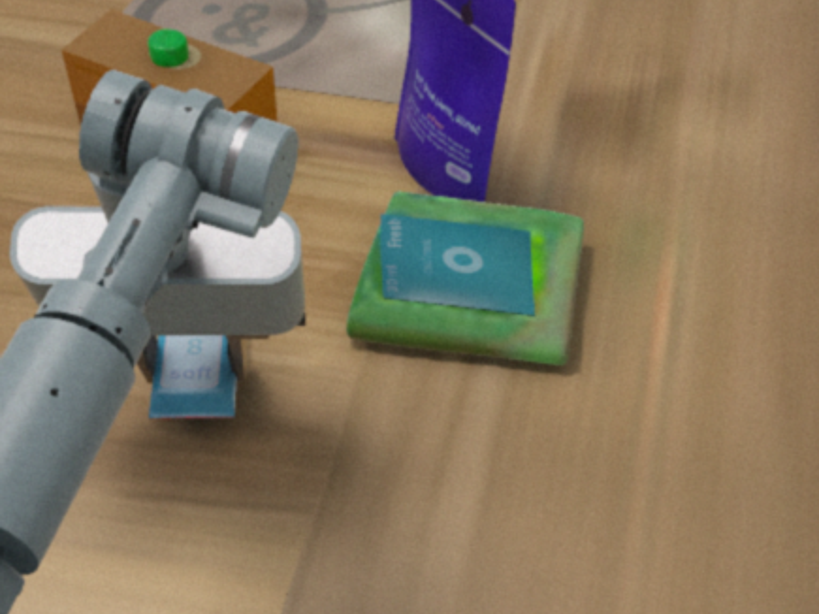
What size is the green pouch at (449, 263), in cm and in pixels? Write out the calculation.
True size ≈ 11.3 cm
Opposite edges: (380, 255), (532, 273)
Size in the image = √((532 - 380)² + (273 - 255)²) = 153 px
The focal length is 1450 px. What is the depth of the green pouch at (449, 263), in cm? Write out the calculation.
Distance from the camera = focal length · true size / size in the image = 1450 · 11.3 / 153 = 107.1 cm
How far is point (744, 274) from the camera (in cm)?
114.4
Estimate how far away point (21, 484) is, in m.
0.58
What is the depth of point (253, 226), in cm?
68.5
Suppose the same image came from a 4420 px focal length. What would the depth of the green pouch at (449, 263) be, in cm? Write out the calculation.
Distance from the camera = focal length · true size / size in the image = 4420 · 11.3 / 153 = 326.4 cm
